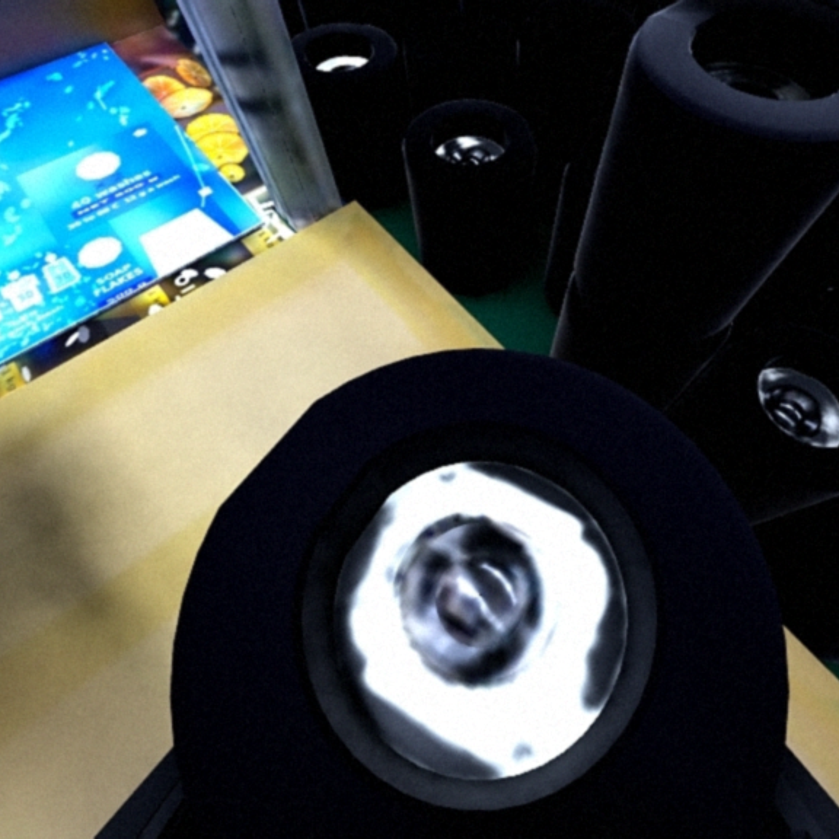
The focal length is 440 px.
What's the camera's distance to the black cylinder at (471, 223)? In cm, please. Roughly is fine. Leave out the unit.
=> 29
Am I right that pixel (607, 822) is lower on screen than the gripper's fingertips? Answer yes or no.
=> yes
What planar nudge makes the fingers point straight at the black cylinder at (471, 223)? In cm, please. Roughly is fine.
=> 1 to the left; 16 up
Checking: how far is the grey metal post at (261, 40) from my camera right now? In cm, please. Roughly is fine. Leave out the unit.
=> 25
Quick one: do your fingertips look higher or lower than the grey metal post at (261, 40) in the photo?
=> lower
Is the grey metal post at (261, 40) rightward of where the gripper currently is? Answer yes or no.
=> no
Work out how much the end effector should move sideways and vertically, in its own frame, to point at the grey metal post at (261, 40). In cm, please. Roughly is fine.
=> 13 to the left; 25 up
